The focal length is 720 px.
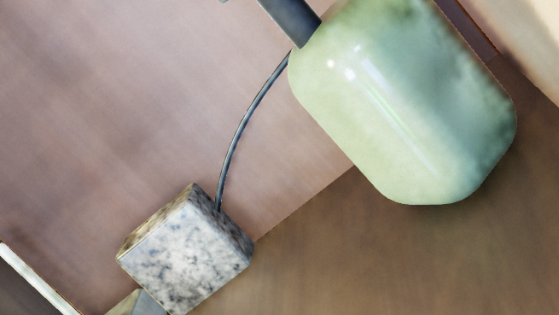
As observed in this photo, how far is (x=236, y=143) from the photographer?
45.7 centimetres

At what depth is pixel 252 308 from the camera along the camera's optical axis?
404 millimetres

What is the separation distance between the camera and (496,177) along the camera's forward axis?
0.32 metres

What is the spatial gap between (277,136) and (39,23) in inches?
6.46

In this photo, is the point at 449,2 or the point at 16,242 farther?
the point at 16,242

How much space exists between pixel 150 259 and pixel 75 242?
0.07 metres

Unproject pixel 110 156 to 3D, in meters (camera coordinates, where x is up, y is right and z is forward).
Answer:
(0.001, -0.111, 0.473)

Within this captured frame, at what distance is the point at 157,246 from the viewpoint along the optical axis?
0.46 meters

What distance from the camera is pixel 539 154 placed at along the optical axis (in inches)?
12.20

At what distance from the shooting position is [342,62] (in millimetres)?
291

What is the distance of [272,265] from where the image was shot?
1.421 feet

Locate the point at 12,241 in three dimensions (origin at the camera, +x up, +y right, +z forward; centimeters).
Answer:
(-5.8, -18.6, 49.9)

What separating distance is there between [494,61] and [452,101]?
0.474 feet

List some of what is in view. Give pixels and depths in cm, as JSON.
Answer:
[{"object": "pale green ornament", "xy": [380, 85], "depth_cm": 29.2}, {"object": "small box", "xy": [184, 253], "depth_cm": 46.1}]

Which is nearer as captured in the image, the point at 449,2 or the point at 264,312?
the point at 264,312

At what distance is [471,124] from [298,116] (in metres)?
0.17

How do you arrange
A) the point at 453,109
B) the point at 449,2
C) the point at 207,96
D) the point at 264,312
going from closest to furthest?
the point at 453,109 → the point at 264,312 → the point at 449,2 → the point at 207,96

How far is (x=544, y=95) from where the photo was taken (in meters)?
0.35
